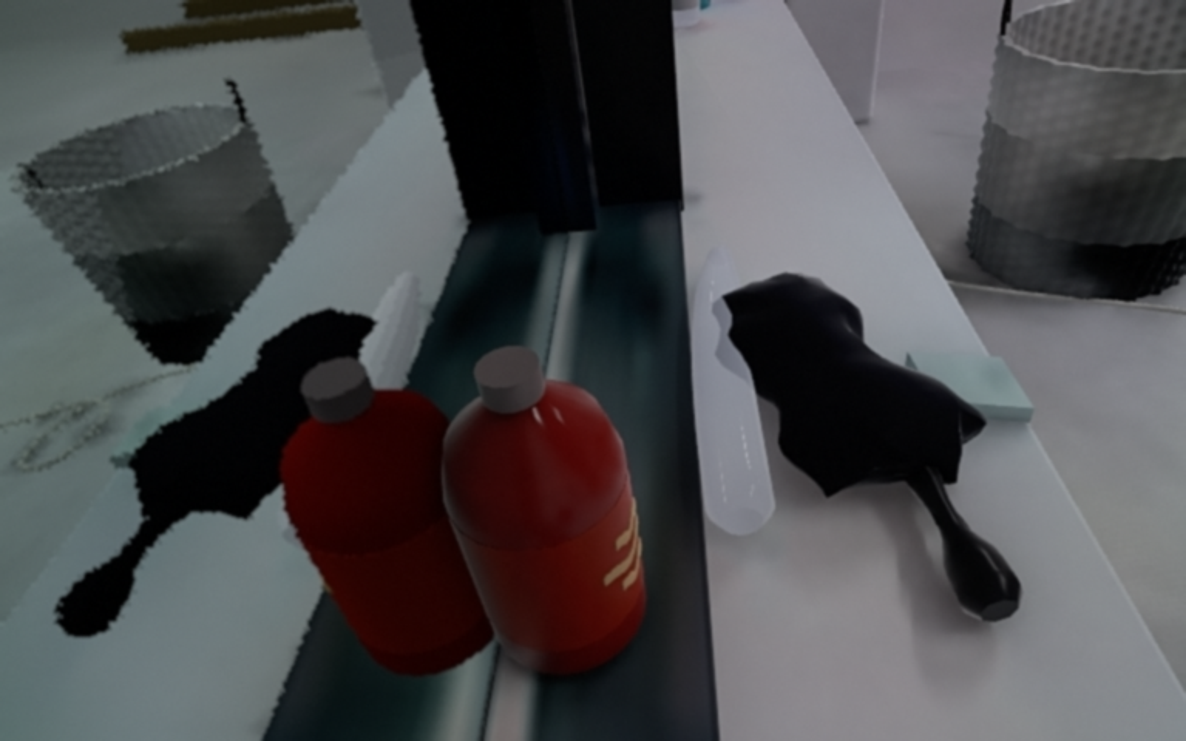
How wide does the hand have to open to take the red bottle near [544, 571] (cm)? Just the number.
9.6
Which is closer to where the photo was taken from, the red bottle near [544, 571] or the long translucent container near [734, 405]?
red bottle
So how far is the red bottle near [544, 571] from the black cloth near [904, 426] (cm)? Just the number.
27.2
